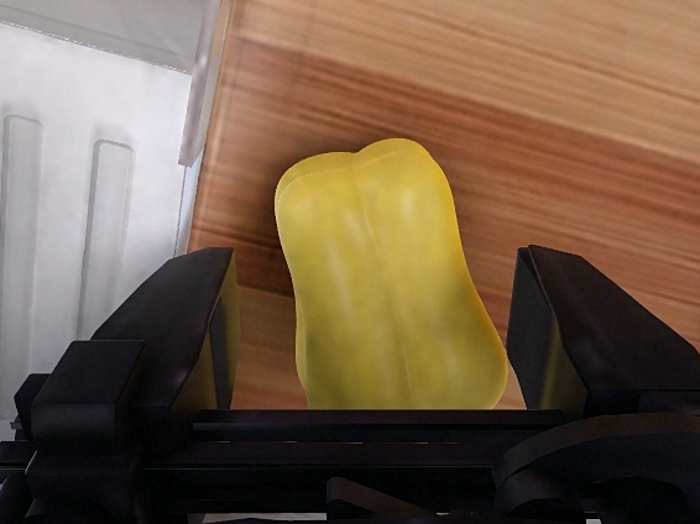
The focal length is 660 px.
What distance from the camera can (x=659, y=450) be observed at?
0.07m

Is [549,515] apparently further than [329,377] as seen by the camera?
No

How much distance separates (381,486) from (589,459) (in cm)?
2.8

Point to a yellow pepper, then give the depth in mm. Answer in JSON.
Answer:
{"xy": [374, 256], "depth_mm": 123}

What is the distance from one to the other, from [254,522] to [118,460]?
0.068 feet

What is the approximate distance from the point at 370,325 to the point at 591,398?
5.2 cm

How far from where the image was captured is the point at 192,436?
8.7 centimetres

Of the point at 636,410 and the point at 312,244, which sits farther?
the point at 312,244

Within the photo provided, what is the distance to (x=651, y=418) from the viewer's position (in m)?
0.07

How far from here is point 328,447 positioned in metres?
0.08

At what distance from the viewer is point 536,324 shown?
10.9 cm

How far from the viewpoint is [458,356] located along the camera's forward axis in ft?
0.42

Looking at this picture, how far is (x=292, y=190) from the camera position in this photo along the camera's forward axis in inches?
4.91

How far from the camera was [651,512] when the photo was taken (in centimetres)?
8.0

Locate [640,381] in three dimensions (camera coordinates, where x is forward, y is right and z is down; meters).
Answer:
(0.083, 0.036, 0.015)

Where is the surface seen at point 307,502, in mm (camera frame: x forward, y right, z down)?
(84, -5, 31)

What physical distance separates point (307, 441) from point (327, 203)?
4.7 cm

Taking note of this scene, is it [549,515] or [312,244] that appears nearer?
[549,515]
